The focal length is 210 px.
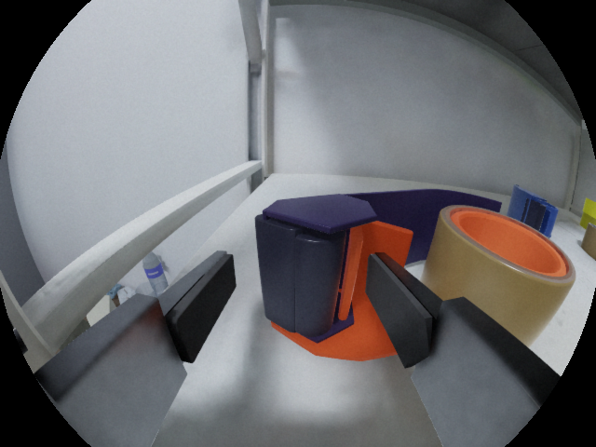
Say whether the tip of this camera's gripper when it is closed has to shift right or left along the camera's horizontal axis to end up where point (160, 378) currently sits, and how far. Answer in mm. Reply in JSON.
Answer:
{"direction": "left", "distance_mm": 29}

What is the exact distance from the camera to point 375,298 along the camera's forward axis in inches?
2.54

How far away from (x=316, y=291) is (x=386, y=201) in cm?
5.8

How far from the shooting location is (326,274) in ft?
0.215

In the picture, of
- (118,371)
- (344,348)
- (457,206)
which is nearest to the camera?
(118,371)

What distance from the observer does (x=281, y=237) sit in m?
0.066

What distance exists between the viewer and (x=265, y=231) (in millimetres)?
69

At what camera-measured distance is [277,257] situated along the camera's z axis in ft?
0.231

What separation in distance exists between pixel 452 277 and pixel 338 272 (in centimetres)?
4.9

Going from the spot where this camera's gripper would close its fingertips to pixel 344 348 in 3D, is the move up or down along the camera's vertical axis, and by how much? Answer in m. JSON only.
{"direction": "down", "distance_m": 0.033}

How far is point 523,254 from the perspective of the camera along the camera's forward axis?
72 mm

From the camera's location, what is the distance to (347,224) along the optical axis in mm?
59

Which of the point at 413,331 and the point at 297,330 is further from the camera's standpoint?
the point at 297,330

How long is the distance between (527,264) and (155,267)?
77.0 centimetres

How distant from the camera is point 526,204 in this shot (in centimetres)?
15.1

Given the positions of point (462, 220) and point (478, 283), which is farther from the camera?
point (462, 220)

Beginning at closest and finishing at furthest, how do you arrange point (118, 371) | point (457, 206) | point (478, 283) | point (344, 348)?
point (118, 371)
point (478, 283)
point (344, 348)
point (457, 206)

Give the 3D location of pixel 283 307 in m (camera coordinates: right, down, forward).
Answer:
(-0.006, 0.033, 0.079)

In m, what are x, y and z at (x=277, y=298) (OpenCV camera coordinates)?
(-0.008, 0.029, 0.079)

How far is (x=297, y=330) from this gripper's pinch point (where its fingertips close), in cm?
2.6

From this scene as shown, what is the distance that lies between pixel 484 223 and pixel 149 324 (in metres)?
0.159

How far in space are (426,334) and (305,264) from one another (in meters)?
0.041

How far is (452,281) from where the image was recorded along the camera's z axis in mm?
67

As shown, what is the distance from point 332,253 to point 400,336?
1.25 inches

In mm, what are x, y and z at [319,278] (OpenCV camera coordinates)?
(7, 18, 66)

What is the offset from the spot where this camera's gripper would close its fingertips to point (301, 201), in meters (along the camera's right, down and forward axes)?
(0.000, -0.027, 0.000)
